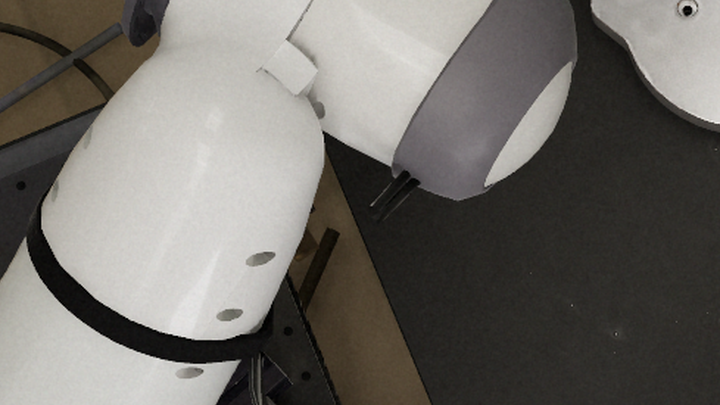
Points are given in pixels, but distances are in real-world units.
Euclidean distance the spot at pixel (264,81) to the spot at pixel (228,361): 13 cm
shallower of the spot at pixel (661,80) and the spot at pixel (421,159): the spot at pixel (421,159)
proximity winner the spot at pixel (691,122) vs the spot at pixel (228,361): the spot at pixel (228,361)
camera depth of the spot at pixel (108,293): 130 cm
